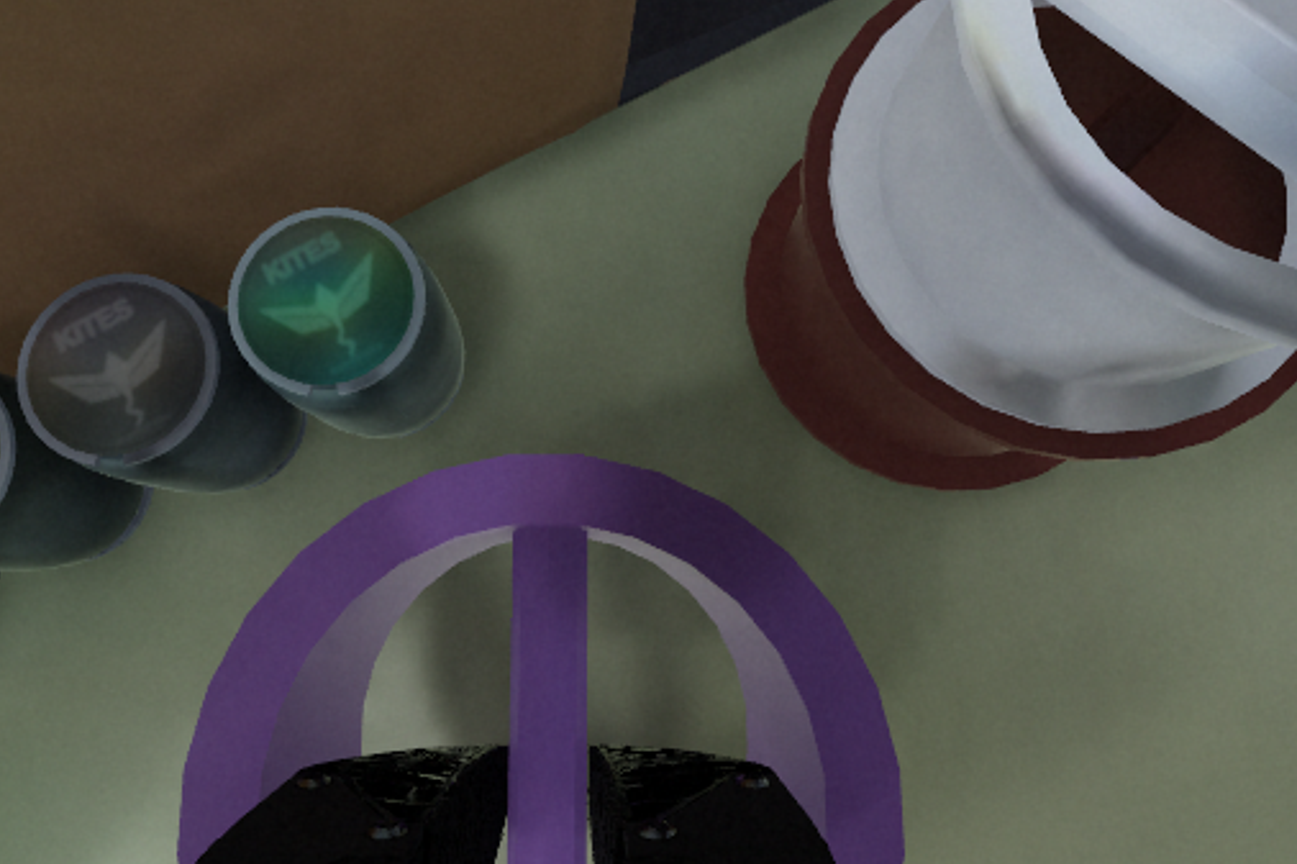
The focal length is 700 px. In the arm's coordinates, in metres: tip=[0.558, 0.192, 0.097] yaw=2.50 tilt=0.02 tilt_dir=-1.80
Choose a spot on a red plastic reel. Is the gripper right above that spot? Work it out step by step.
Red plastic reel: at (839, 352)
Spot straight below the gripper: (563, 698)
Gap right in the image ~ 0.087 m
Gap up in the image ~ 0.111 m
Image right, in the arm's axes = (cos(yaw), sin(yaw)) = (cos(2.50), sin(2.50)) = (-0.801, 0.598)
Image up, in the arm's axes = (-sin(yaw), cos(yaw)) = (-0.598, -0.801)
Move = gap right * image right + gap up * image up = 0.087 * (-0.801, 0.598) + 0.111 * (-0.598, -0.801) = (-0.136, -0.037) m
New position = tip + move = (0.558, 0.192) + (-0.136, -0.037) = (0.422, 0.155) m
Length of the move = sqrt((-0.136)**2 + (-0.037)**2) = 0.141 m
Lined up (within 0.02 m)? 0.141 >= 0.02, so no
